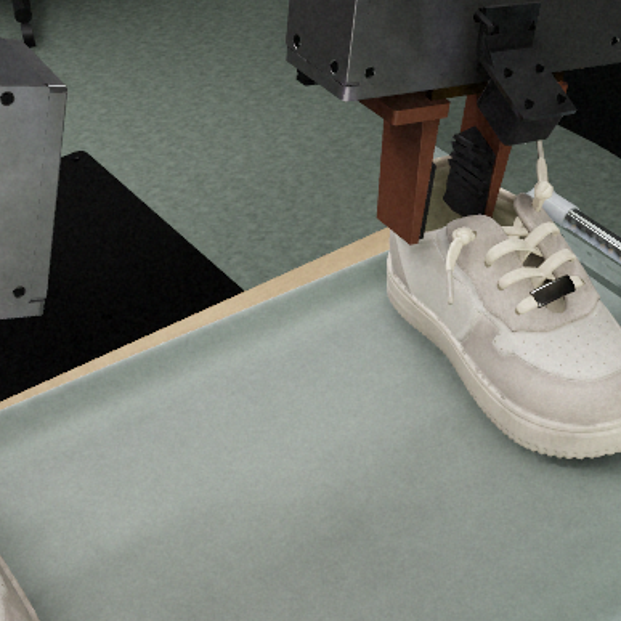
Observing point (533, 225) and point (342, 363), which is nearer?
point (533, 225)

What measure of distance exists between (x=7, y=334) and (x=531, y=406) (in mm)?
836

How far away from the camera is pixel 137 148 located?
228.4 centimetres

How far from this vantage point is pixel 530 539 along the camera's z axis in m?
0.435

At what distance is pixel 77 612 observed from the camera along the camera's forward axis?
0.425 meters

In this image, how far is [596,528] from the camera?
0.436 m

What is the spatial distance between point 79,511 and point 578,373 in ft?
0.696

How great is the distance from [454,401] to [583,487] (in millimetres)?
73

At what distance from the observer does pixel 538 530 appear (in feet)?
1.438

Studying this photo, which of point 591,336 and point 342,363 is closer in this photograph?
point 591,336

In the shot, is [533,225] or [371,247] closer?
[533,225]

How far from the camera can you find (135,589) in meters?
0.431

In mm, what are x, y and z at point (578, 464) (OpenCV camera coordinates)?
(111, 64, 465)

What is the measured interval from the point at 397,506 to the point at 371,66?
0.567 feet

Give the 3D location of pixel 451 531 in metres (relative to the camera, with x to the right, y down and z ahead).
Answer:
(0.056, 0.087, 0.441)

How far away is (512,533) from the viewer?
0.438 metres

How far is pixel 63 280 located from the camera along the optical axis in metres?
1.261
